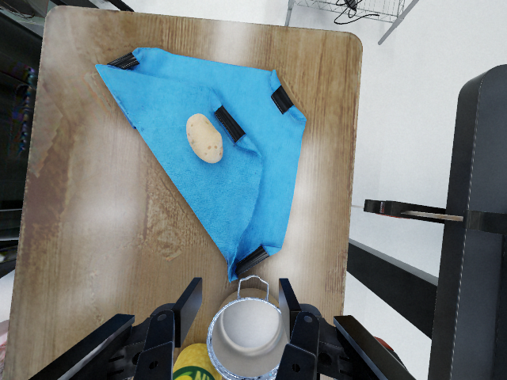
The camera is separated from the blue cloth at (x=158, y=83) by 206 millimetres.
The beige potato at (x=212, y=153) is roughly 35 millimetres across.
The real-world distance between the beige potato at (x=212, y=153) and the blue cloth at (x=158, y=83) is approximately 133 millimetres.
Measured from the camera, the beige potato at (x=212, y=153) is 175 millimetres away.
